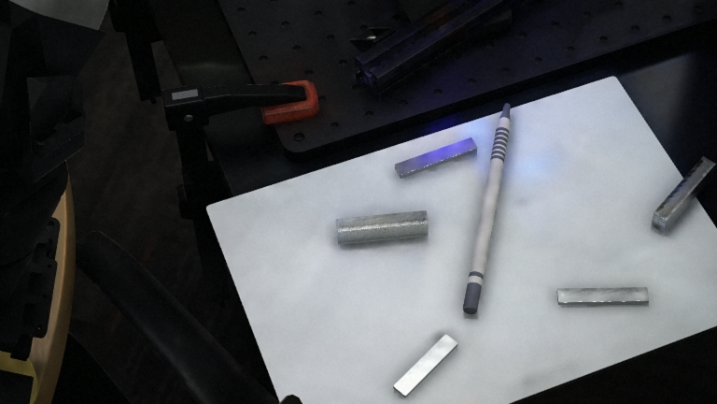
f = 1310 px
Question: I'd like the distance from the camera to the grey metal bar at x=457, y=148. (Unit: cm) Reply in plain English.
Answer: The depth is 88 centimetres.

Question: Determine whether the black chair at x=181, y=338 is positioned at a distance of less than 200 centimetres from the camera. True or false?
Answer: True

Question: Say which is more distant from the camera: pixel x=209, y=10 or pixel x=387, y=319. Reply in plain English.
Answer: Pixel x=209, y=10, I'd say.

Question: what is distance of pixel x=631, y=20 to the camera
(Unit: cm) Reply in plain English.
Answer: Roughly 94 centimetres from the viewpoint.

Question: How far does pixel x=354, y=303 lie from the point of view of this shot, in cm? Reply in plain English.
Answer: About 82 centimetres.

Question: Is the camera more than 40 centimetres away from the pen at x=486, y=206? True or false?
Answer: True

Question: Could you check if the grey metal block at x=688, y=184 is closer to the camera than 100 centimetres? True or false?
Answer: True

Question: Pixel x=404, y=322 nearer to the lens than pixel x=147, y=382? True or false?
Answer: True

